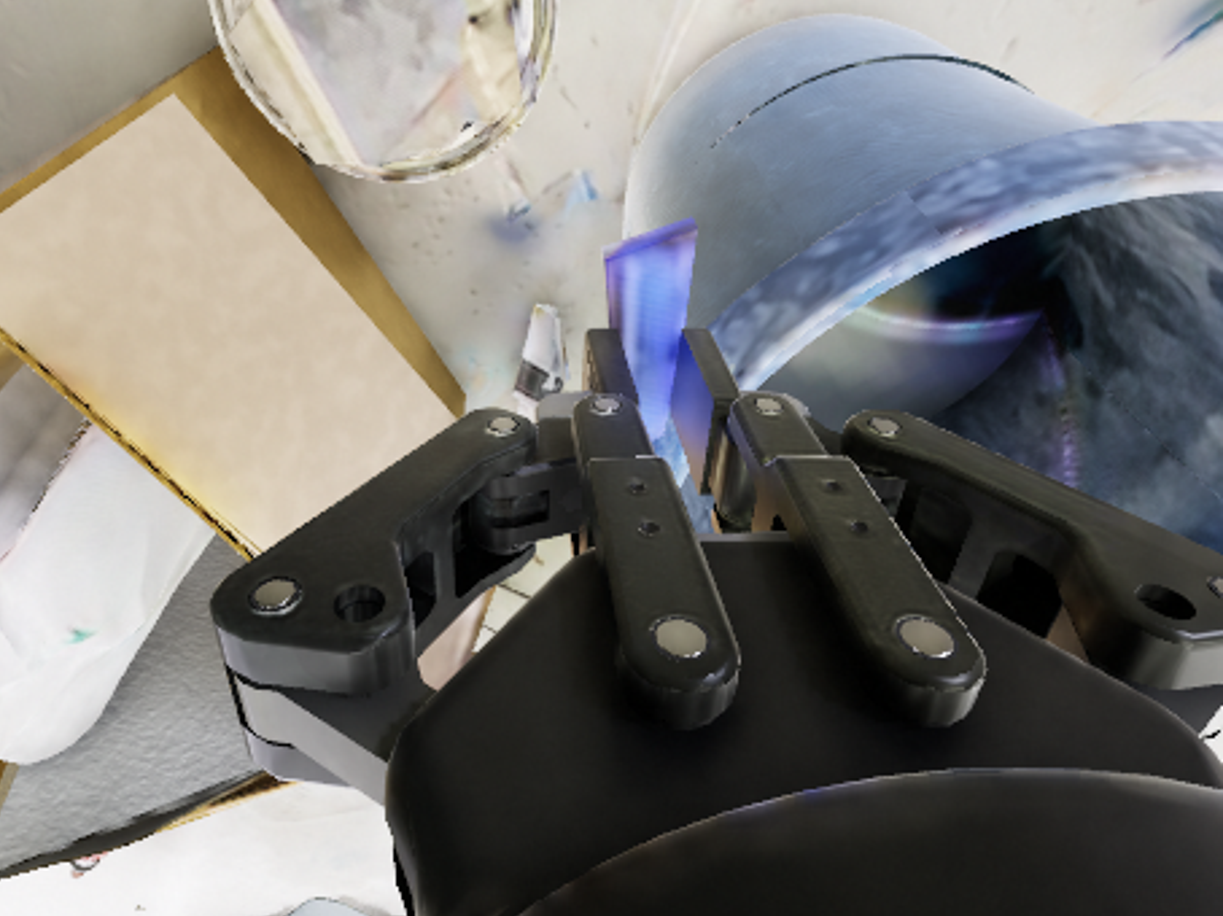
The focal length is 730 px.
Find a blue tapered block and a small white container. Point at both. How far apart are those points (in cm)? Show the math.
Blue tapered block: at (637, 308), depth ≈ 16.1 cm
Small white container: at (537, 359), depth ≈ 52.0 cm
Difference in the image plane ≈ 2.8 cm
Depth difference = 52.0 - 16.1 = 35.9 cm
Straight-line distance = √(difference in the image plane² + depth difference²) = √(2.8² + 35.9²) = 36.0 cm
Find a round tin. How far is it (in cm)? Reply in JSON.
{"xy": [448, 168], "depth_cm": 37.5}
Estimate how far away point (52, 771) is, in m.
0.323
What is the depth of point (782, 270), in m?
0.207
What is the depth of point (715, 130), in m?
0.347
